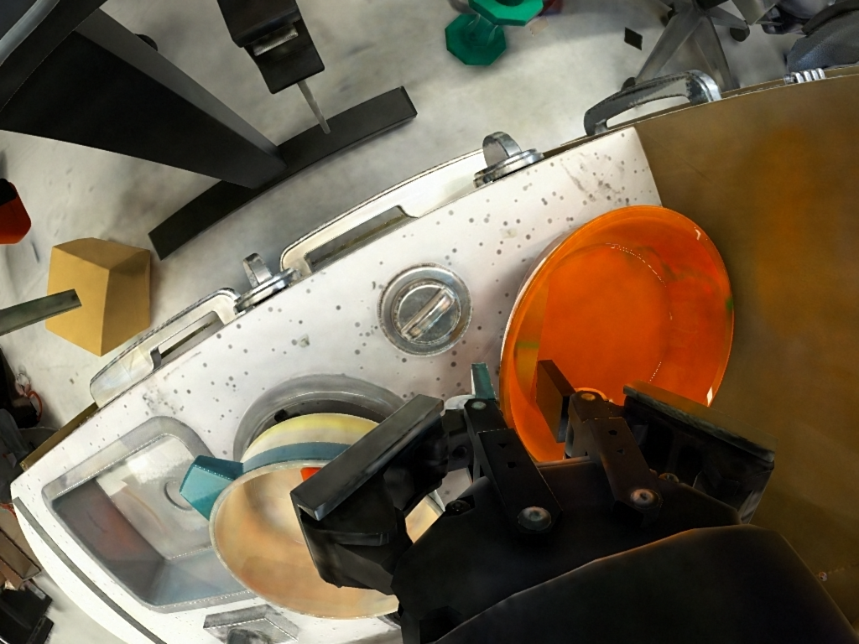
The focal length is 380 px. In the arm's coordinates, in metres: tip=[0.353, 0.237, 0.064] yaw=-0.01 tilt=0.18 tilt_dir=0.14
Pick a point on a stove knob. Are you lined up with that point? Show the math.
Stove knob: at (433, 306)
Going straight down, the gripper lands at: (505, 373)
Gap right in the image ~ -0.028 m
Gap up in the image ~ 0.028 m
Image right, in the arm's axes = (cos(yaw), sin(yaw)) = (cos(-0.01), sin(-0.01)) = (1.000, -0.010)
Image up, in the arm's axes = (-sin(yaw), cos(yaw)) = (0.010, 1.000)
Move = gap right * image right + gap up * image up = -0.028 * (1.000, -0.010) + 0.028 * (0.010, 1.000) = (-0.028, 0.028) m
Target = tip + move = (0.353, 0.237) + (-0.028, 0.028) = (0.325, 0.265) m
Length of the move = sqrt((-0.028)**2 + 0.028**2) = 0.040 m
Lined up (within 0.02 m)? 0.040 >= 0.02, so no
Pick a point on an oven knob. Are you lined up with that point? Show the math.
Oven knob: at (494, 158)
Going straight down, the gripper lands at: (505, 373)
Gap right in the image ~ 0.032 m (as if seen from straight overhead; perspective puts the point's pixel left of the landing spot)
Gap up in the image ~ 0.115 m
Image right, in the arm's axes = (cos(yaw), sin(yaw)) = (cos(-0.01), sin(-0.01)) = (1.000, -0.010)
Image up, in the arm's axes = (-sin(yaw), cos(yaw)) = (0.010, 1.000)
Move = gap right * image right + gap up * image up = 0.032 * (1.000, -0.010) + 0.115 * (0.010, 1.000) = (0.033, 0.115) m
Target = tip + move = (0.353, 0.237) + (0.033, 0.115) = (0.386, 0.352) m
Length of the move = sqrt(0.033**2 + 0.115**2) = 0.120 m
Lined up (within 0.02 m)? 0.120 >= 0.02, so no
